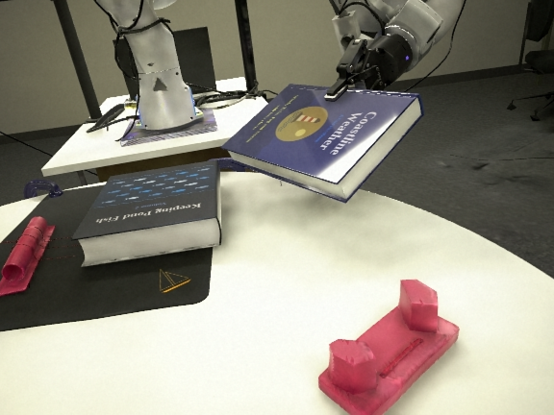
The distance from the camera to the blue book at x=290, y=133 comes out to twenty-four inches.
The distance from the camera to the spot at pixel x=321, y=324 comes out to seventeen inches.
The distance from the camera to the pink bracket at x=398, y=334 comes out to fifteen inches.
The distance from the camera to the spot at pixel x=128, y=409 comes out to fourteen inches.
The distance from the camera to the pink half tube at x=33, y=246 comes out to twenty-three inches.
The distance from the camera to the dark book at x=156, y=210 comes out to twenty-three inches.
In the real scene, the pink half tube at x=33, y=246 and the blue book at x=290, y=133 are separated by seventeen inches, point to point.
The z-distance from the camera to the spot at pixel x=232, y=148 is twenty-six inches.
